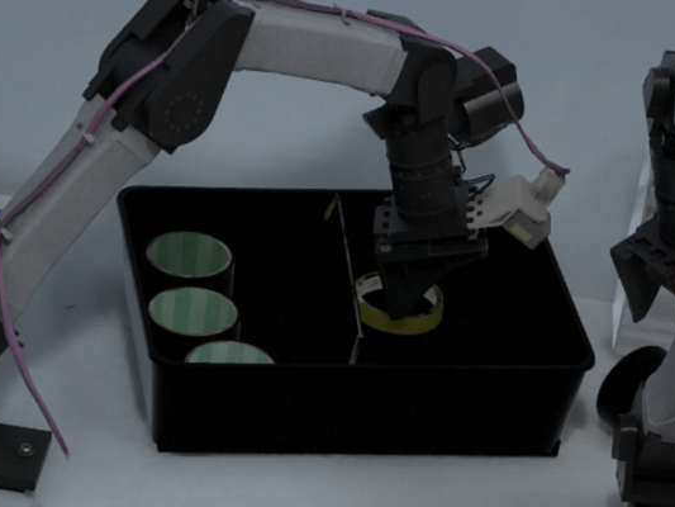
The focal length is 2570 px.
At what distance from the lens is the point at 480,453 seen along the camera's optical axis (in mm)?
2265

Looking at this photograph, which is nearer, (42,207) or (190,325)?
(42,207)

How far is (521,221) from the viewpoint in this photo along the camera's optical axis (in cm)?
229.3

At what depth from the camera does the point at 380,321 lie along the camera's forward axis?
7.833 ft

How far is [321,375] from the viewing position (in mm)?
2184

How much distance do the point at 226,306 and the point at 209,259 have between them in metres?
0.110

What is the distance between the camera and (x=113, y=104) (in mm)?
2122

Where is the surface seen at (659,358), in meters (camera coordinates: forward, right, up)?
(2.295, 0.287, -0.093)

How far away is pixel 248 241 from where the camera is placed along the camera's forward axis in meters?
2.447

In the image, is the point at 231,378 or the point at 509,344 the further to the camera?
the point at 509,344

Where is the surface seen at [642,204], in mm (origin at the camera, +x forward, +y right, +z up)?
(2384, 283, 45)

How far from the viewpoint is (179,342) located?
7.434 ft

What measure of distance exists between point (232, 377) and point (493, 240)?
41.2 cm

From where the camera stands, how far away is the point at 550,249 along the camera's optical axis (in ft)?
7.832

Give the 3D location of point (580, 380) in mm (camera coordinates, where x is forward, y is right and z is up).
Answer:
(2241, 212, -111)

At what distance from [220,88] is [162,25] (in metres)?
0.083

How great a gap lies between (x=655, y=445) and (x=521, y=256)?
0.414 metres

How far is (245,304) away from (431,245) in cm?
20.1

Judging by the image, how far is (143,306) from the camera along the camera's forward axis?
2222 mm

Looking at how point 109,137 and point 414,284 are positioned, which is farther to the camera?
point 414,284

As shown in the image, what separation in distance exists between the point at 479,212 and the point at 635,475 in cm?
30.8
